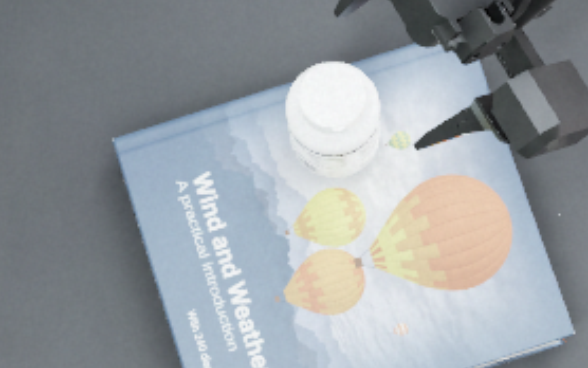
| point (269,206) range from camera | 1.31m |
| direct distance point (159,326)–point (15,49) | 0.21m |
| point-to-point distance point (176,278)–point (563,174) | 0.26m |
| point (176,278) depth from viewpoint | 1.30m |
| point (159,326) z distance from camera | 1.34m |
| point (421,41) camera range | 1.08m |
